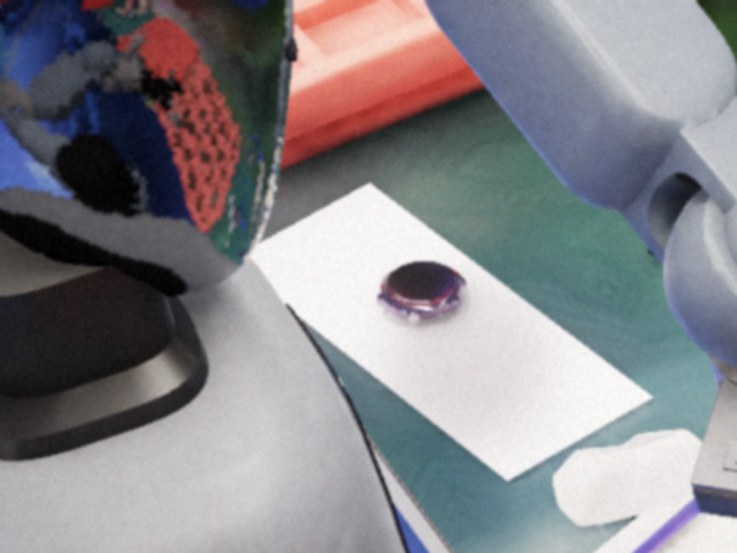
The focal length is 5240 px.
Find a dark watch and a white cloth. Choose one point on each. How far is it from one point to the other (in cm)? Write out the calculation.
Dark watch: at (427, 285), depth ≈ 300.2 cm
White cloth: at (623, 483), depth ≈ 286.7 cm
Difference in the image plane ≈ 16.5 cm
Depth difference = 300.2 - 286.7 = 13.5 cm
Straight-line distance = sqrt(difference in the image plane^2 + depth difference^2) = sqrt(16.5^2 + 13.5^2) = 21.3 cm
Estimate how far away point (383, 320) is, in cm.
300.1
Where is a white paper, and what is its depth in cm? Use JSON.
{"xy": [506, 388], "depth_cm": 294.7}
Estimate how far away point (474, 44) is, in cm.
248.3
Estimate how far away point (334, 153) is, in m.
3.128
